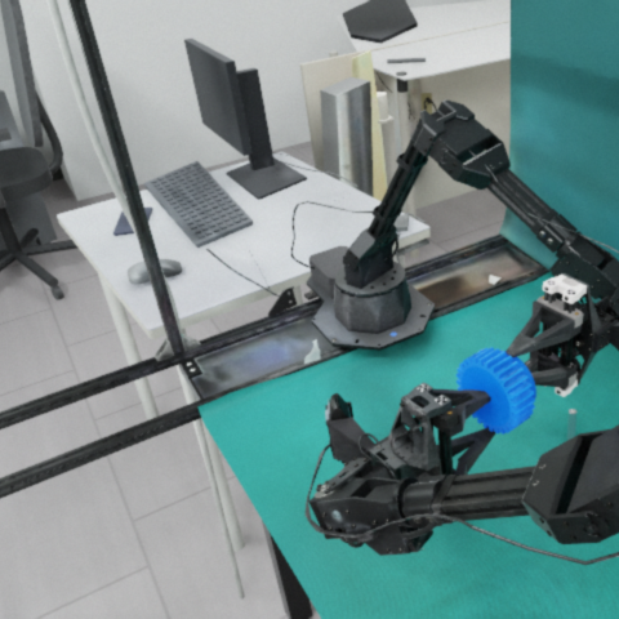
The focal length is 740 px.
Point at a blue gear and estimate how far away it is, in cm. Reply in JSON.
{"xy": [516, 400], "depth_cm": 82.9}
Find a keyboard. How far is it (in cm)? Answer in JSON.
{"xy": [194, 188], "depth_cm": 199.3}
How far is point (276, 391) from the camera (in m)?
1.218
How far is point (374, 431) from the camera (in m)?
1.126
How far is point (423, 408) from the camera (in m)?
0.781
